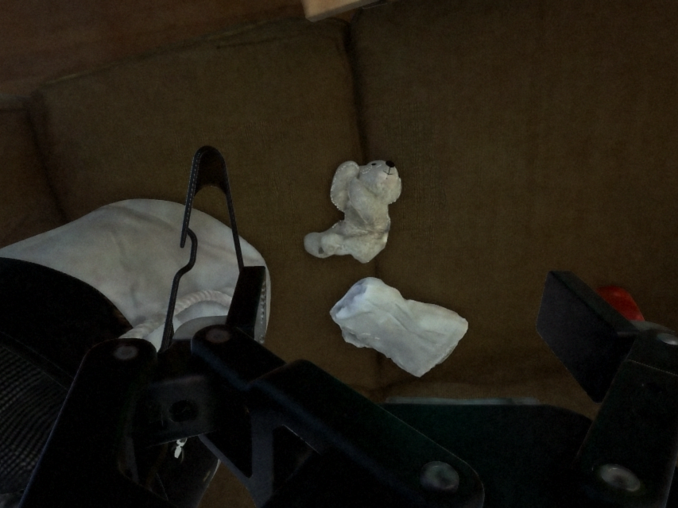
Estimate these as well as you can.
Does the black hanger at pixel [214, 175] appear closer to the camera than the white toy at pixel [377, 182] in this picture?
Yes.
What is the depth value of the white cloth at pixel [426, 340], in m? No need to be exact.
0.84 m from the camera.
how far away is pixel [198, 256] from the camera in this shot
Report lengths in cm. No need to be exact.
Looks like 71 cm.
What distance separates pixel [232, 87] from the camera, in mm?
Roughly 780 mm.
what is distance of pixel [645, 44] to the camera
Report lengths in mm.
About 690 mm.
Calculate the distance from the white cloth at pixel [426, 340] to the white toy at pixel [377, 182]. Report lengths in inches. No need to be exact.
Roughly 10 in in a straight line.
